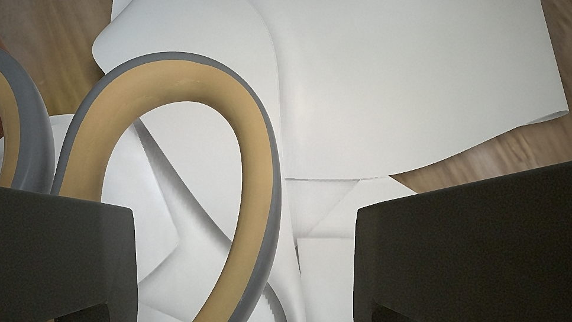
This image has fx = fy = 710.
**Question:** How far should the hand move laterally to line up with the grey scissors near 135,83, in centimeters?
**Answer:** Left by 2 centimeters

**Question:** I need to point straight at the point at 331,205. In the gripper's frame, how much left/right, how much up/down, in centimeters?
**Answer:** Right by 3 centimeters / down by 7 centimeters

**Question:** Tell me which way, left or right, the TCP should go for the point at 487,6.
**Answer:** Right

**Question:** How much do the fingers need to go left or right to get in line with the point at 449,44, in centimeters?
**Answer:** Right by 10 centimeters

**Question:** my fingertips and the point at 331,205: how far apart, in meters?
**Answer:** 0.25 meters

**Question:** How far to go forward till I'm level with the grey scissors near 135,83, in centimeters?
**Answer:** 4 centimeters

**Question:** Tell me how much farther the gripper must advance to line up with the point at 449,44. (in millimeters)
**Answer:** 284 millimeters

